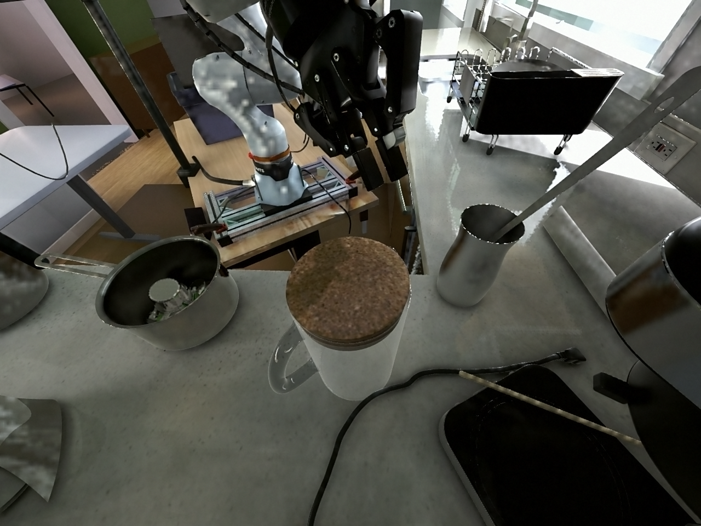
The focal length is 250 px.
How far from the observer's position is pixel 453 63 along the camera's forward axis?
1422mm

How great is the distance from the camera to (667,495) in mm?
253

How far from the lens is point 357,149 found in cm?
23.2

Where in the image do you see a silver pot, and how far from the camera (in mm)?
(127, 299), 409 mm

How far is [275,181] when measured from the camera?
0.78m

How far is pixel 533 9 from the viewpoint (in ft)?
3.58

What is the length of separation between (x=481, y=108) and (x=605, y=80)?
260 mm

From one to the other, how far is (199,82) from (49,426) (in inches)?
26.52

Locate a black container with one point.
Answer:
[555, 92]

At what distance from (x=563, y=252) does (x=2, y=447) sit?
0.86 m

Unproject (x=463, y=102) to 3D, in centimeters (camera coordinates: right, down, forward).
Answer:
(39.0, -55.5, 87.8)

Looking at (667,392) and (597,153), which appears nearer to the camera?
(667,392)

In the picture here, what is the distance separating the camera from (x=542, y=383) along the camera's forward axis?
32.4cm

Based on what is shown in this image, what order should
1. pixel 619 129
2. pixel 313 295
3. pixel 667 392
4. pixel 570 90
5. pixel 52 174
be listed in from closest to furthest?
pixel 667 392 → pixel 313 295 → pixel 570 90 → pixel 619 129 → pixel 52 174

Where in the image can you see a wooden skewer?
[526, 398]

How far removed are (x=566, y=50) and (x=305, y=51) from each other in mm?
1350

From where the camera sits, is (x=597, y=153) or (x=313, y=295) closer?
(x=313, y=295)

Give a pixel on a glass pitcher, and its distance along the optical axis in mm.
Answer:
(344, 370), 248 mm

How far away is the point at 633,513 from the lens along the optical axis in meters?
0.25

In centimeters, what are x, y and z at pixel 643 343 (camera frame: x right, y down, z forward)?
(9.7, 2.7, 8.4)

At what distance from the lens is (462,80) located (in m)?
0.84
